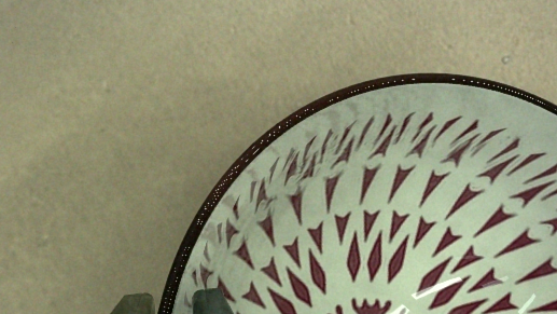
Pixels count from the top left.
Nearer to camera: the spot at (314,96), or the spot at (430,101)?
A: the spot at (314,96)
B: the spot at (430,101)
B
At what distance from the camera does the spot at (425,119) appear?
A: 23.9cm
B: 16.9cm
B
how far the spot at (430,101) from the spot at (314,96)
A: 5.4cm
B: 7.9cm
B
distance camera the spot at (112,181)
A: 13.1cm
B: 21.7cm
B
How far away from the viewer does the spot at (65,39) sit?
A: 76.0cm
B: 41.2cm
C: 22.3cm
C
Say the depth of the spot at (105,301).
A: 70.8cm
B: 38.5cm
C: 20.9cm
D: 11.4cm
C
